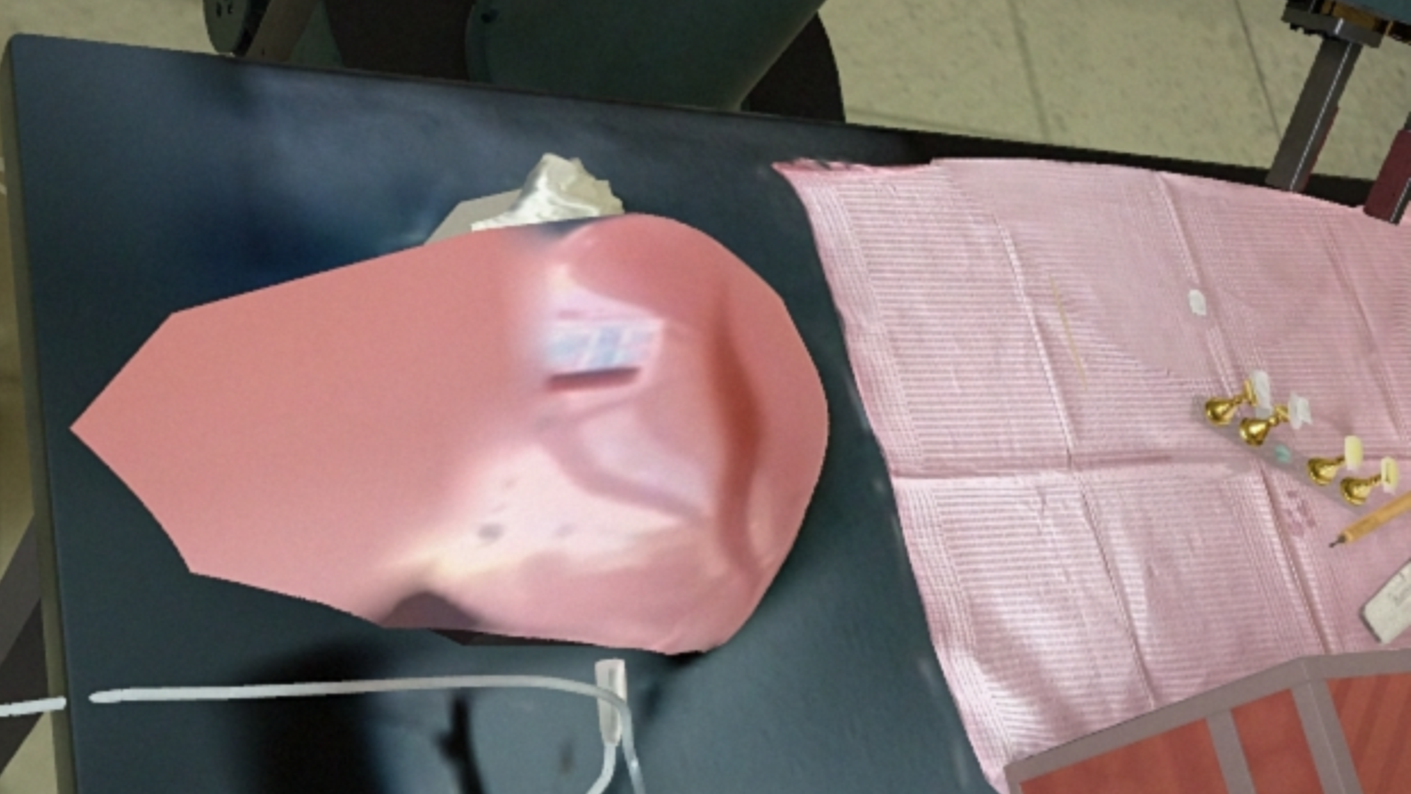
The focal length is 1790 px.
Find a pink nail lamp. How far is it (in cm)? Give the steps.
Location: (632, 352)
Opposite edges: (88, 408), (827, 441)
Apparent size = √((827 - 88)² + (441 - 408)²) = 740 px
Physical size ≈ 26.9 cm
Depth = focal length × physical size / apparent size = 1790 × 26.9 / 740 = 65.1 cm
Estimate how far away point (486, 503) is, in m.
0.634
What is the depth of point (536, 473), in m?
0.639
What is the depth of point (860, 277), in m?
0.809
